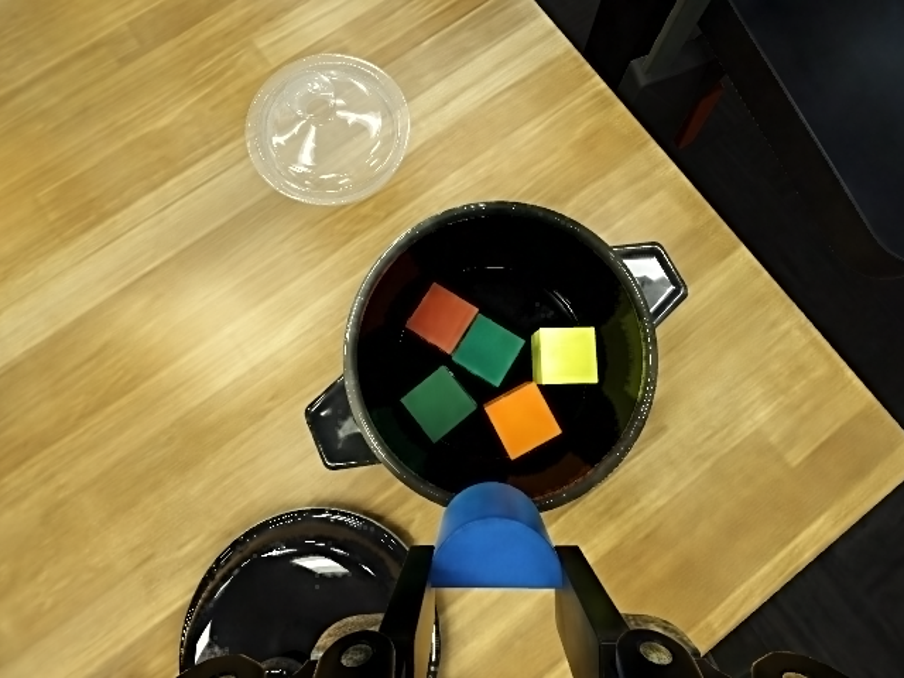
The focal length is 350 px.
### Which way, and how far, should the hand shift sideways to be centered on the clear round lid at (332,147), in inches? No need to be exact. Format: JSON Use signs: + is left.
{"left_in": 3}

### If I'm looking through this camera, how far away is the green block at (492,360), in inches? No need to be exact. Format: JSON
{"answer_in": 6}

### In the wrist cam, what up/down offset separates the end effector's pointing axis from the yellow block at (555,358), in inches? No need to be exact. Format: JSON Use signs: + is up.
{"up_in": 3}

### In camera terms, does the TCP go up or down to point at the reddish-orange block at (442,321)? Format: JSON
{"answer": "up"}

